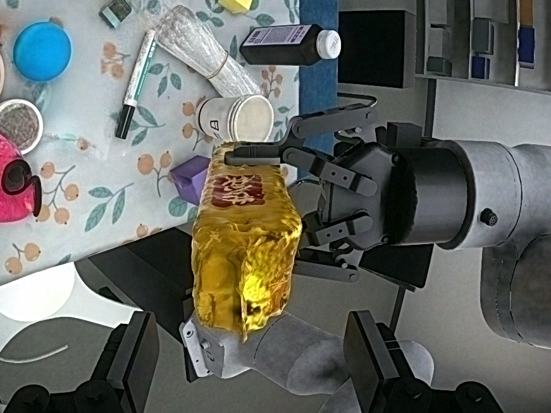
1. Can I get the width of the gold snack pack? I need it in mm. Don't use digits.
forty-seven millimetres
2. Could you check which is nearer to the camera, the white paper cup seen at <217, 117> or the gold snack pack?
the gold snack pack
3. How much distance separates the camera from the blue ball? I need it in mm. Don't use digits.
three hundred five millimetres
